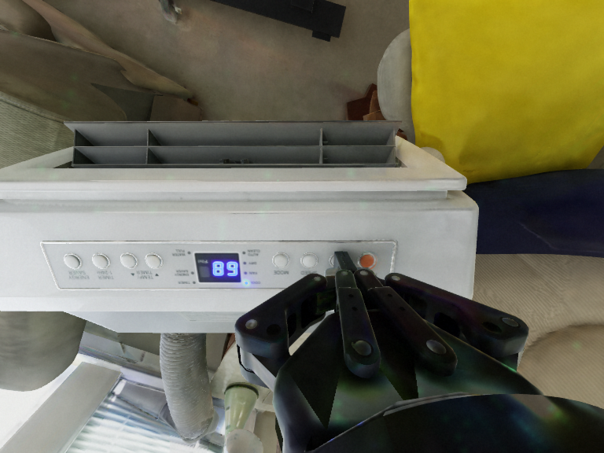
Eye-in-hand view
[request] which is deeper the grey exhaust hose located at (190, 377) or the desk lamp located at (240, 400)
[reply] The desk lamp
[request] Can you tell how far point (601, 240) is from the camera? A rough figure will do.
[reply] Approx. 34 centimeters
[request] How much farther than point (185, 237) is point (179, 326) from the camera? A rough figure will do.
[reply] Approx. 10 centimeters
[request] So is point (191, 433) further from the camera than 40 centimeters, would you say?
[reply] Yes
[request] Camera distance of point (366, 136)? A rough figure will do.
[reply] Approx. 21 centimeters
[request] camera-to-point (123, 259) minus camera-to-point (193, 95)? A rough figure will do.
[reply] Approx. -64 centimeters
